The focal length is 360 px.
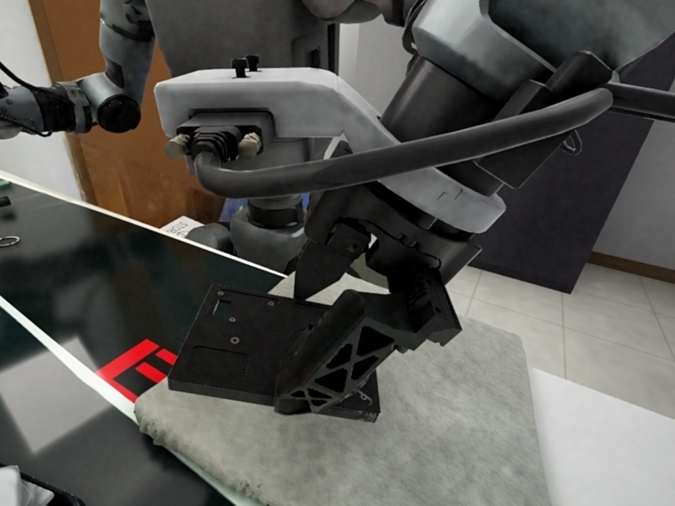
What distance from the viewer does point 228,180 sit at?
0.071m

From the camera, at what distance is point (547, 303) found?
178.9 cm

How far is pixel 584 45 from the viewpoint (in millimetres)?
98

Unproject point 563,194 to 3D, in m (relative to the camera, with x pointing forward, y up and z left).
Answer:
(1.711, 0.266, -1.036)

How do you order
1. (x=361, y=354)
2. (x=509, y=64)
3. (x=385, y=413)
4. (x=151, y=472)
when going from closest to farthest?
(x=509, y=64)
(x=361, y=354)
(x=151, y=472)
(x=385, y=413)

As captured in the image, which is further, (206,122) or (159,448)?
(159,448)

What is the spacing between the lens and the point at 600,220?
168.4 cm

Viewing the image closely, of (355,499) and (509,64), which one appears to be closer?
(509,64)

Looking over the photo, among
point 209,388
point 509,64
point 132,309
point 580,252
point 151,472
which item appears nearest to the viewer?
point 509,64

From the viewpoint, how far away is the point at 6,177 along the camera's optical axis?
1.834 ft

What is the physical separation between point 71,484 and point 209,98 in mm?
200

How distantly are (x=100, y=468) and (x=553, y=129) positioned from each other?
0.240m

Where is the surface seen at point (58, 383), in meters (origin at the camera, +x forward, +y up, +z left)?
(0.220, -0.085, 0.183)

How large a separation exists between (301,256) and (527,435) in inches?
6.62

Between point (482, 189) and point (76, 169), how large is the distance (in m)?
1.242

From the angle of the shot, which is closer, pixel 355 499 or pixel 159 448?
pixel 355 499

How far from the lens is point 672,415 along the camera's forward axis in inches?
48.71

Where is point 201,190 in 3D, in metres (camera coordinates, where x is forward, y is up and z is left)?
(1.480, 0.262, 0.577)

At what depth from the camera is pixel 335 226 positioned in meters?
0.124

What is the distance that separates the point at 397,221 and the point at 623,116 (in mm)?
1875

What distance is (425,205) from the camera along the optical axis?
11.0cm

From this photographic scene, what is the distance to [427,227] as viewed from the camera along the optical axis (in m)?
0.116

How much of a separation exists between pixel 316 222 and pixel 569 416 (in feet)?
0.738
